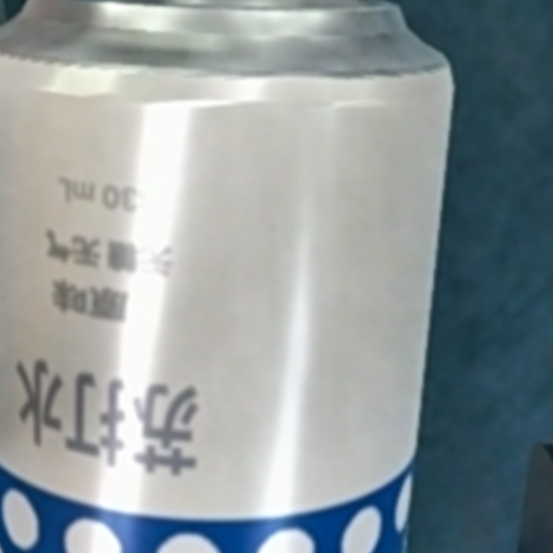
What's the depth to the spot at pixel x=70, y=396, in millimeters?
~150 mm.
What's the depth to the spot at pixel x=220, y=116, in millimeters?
~137 mm.
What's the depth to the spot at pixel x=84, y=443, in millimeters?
~151 mm.
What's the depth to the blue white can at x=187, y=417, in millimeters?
~147 mm.
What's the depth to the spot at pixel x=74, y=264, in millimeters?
~145 mm.
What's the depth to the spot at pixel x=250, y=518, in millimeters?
~152 mm.
